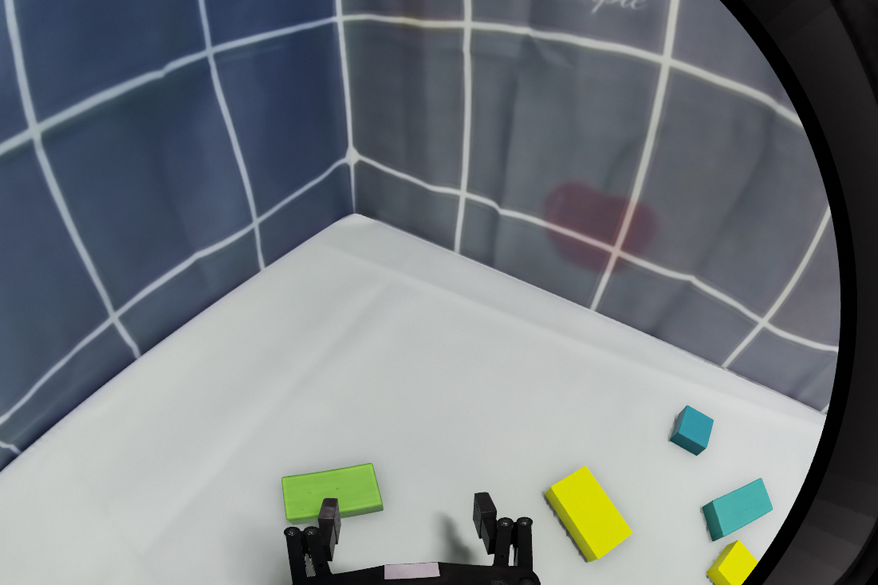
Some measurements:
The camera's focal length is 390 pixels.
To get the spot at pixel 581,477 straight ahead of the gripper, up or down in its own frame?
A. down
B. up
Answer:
A. down
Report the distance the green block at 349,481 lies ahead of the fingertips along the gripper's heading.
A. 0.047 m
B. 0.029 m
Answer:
A. 0.047 m
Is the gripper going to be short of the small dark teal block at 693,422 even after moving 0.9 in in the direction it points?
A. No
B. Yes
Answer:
B. Yes
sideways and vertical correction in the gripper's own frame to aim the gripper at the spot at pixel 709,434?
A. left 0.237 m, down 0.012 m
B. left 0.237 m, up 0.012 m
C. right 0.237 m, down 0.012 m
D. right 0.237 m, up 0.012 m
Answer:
C. right 0.237 m, down 0.012 m
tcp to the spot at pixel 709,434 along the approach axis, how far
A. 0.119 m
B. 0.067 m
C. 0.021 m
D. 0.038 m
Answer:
D. 0.038 m
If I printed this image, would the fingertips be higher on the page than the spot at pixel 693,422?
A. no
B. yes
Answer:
A. no
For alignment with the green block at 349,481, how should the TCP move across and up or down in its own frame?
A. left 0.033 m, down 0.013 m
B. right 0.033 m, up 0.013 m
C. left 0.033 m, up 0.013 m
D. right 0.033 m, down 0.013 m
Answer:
A. left 0.033 m, down 0.013 m
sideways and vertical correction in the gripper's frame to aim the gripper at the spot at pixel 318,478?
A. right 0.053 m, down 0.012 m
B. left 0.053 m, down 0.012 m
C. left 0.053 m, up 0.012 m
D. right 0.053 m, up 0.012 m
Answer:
B. left 0.053 m, down 0.012 m
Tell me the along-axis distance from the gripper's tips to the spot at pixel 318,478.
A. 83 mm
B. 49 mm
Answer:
B. 49 mm
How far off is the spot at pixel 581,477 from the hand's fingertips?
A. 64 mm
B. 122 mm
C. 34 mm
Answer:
B. 122 mm
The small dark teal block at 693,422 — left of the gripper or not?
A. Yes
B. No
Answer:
B. No
